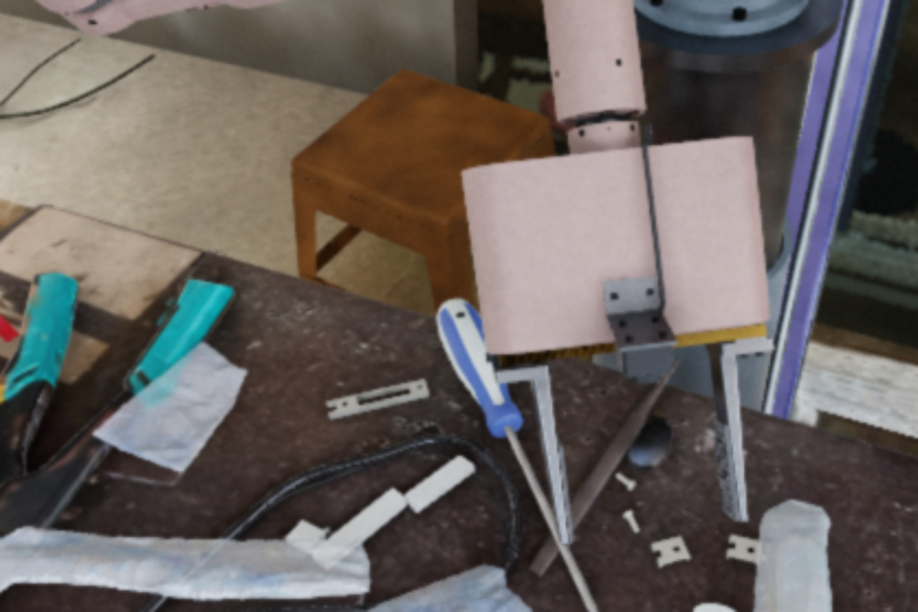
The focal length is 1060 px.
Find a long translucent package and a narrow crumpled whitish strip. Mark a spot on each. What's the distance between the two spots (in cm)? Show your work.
Long translucent package: at (789, 575), depth ~ 61.1 cm
Narrow crumpled whitish strip: at (166, 575), depth ~ 61.3 cm
Gap across the image ~ 36.0 cm
Depth gap = 61.3 - 61.1 = 0.2 cm
Total distance = sqrt(gap across the image**2 + depth gap**2) = sqrt(36.0**2 + 0.2**2) = 36.0 cm
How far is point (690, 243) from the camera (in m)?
0.529
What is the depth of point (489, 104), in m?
1.716
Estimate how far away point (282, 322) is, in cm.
80.3
